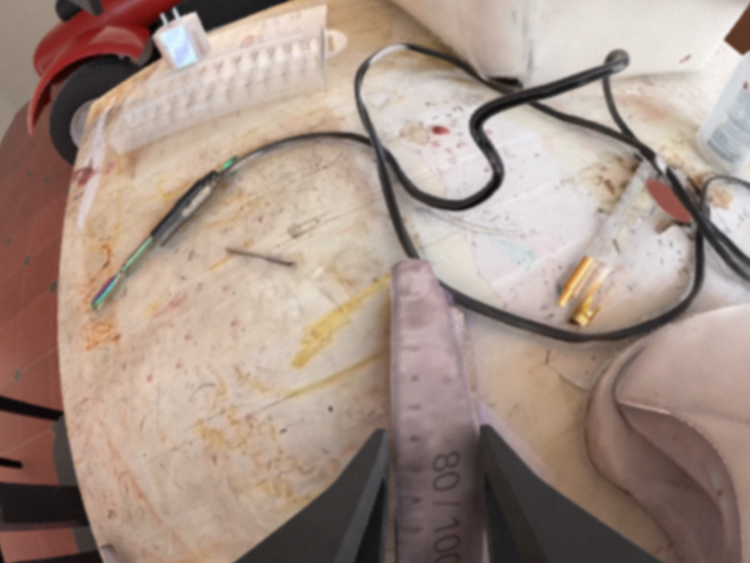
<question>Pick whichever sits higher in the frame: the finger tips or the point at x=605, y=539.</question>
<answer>The finger tips.</answer>
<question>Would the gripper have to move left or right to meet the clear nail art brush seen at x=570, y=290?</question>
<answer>right</answer>
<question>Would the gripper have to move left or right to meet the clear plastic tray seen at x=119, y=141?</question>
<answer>left</answer>
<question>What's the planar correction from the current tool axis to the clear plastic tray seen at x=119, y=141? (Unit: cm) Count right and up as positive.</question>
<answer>(-22.3, 11.1)</answer>
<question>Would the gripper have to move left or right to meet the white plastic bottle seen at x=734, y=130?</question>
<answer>right</answer>
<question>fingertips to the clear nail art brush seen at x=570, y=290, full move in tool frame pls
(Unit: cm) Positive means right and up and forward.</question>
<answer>(5.9, 2.6, 5.8)</answer>
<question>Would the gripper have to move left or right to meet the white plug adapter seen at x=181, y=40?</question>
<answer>left</answer>
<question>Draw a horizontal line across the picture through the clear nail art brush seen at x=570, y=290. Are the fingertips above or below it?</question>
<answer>Below.</answer>
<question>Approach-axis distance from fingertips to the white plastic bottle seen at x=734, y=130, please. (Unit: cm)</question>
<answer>11.1</answer>
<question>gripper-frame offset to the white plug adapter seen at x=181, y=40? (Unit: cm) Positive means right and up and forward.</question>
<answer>(-20.9, 19.8, 21.0)</answer>
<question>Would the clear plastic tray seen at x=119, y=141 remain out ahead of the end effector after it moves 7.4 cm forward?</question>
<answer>Yep.</answer>
